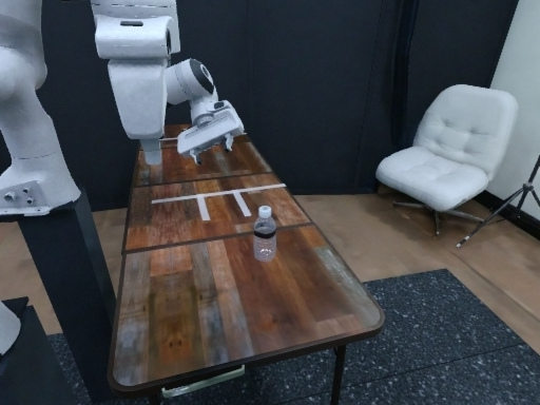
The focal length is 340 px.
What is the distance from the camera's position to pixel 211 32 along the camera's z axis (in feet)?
7.003

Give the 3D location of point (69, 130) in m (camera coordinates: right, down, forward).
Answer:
(-1.327, -0.477, 2.213)

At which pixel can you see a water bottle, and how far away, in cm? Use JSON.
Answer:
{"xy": [268, 226], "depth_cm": 88.1}

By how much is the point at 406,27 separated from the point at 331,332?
194.5 cm

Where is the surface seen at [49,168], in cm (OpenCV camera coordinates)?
(-56.7, -8.8, 85.9)

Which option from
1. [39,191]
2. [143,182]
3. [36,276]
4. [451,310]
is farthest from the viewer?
[36,276]

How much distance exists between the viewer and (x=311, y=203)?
2690 mm

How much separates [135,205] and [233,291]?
58.7 cm

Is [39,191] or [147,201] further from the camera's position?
[147,201]

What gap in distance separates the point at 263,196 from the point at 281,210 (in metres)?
0.122

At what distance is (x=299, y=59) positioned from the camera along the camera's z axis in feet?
7.476

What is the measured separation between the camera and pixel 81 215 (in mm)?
954

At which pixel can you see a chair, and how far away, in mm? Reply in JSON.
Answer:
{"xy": [471, 135], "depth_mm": 2052}

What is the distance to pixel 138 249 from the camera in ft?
3.213

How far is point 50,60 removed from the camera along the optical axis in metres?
2.001

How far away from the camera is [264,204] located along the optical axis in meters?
1.228

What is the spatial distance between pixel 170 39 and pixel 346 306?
67.1 centimetres

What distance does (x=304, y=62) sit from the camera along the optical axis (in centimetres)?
229.0

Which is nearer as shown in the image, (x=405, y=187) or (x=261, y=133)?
(x=405, y=187)
